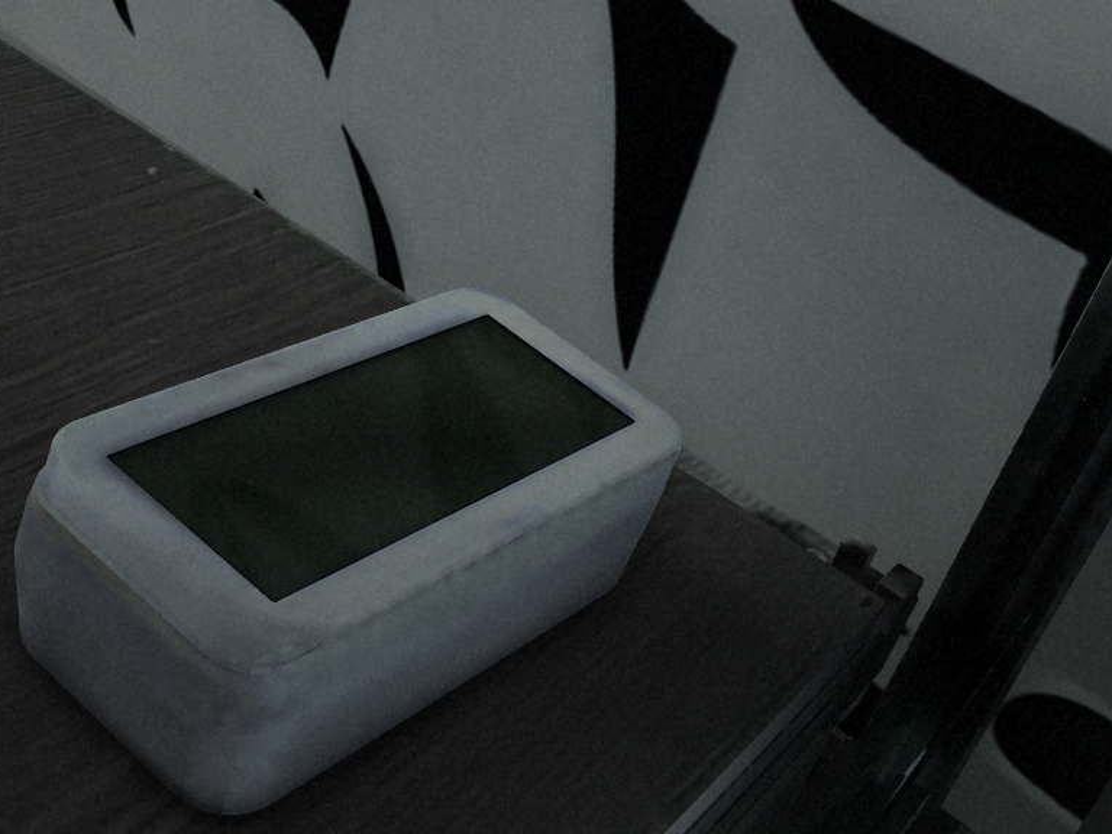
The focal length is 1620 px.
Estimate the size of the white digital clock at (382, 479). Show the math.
Physical span ≈ 13.8 cm
Edge pixels: (59, 683), (584, 353)
Apparent span = √((584 − 59)² + (683 − 353)²) = 620 px
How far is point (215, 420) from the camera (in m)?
0.33
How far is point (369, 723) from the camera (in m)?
0.33
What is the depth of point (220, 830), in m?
0.30
